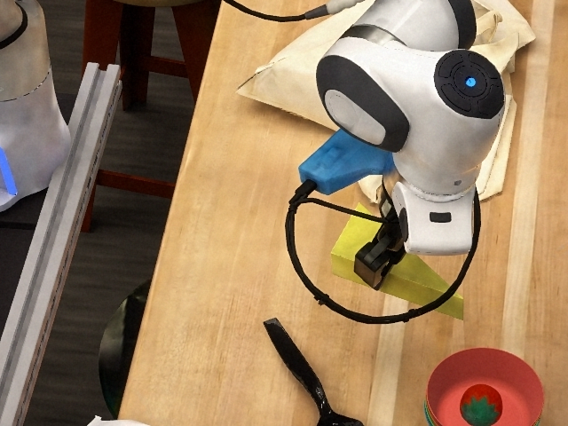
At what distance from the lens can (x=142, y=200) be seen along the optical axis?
3.627 meters

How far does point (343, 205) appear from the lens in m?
2.297

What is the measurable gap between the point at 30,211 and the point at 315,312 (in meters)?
0.352

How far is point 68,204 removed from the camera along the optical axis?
2.247 meters

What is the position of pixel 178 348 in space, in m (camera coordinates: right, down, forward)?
(-0.115, 0.147, 2.164)

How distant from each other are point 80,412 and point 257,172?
1104 millimetres

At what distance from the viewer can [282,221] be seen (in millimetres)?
2282

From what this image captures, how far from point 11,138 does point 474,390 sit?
59.3 cm

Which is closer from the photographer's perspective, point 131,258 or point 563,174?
point 563,174

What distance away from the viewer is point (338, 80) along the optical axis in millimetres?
1837

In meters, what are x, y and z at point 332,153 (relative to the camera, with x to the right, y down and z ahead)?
(0.047, -0.058, 1.940)

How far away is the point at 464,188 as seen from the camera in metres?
1.891

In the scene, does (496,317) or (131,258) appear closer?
(496,317)

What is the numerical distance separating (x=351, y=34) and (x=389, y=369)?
1.444 feet

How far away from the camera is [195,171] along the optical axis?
2.337 m

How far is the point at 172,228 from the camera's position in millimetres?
2279

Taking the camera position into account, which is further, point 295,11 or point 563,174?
point 295,11

